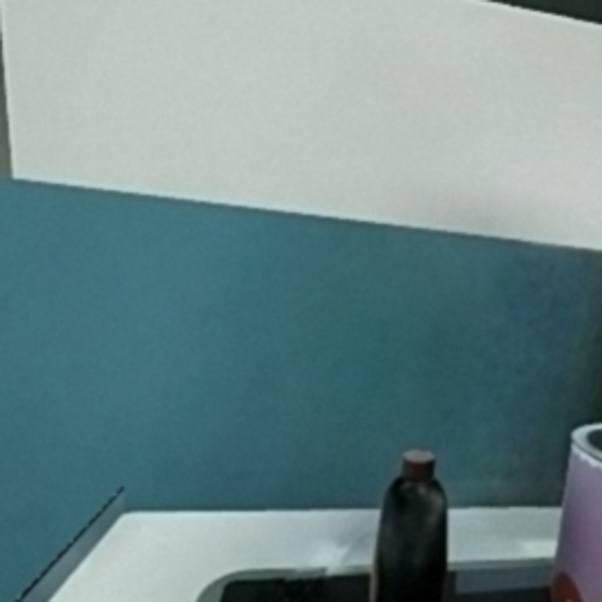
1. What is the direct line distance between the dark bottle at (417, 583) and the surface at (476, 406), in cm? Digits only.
15.2
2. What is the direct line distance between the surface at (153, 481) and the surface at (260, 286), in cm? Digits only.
11.5
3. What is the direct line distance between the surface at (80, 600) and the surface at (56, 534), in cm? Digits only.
11.4
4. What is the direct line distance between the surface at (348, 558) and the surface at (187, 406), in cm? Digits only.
11.7
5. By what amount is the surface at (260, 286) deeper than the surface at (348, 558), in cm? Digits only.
8.0
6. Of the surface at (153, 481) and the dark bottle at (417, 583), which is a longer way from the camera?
surface at (153, 481)
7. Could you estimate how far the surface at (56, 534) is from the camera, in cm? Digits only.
23.5
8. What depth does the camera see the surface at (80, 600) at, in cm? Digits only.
13.8
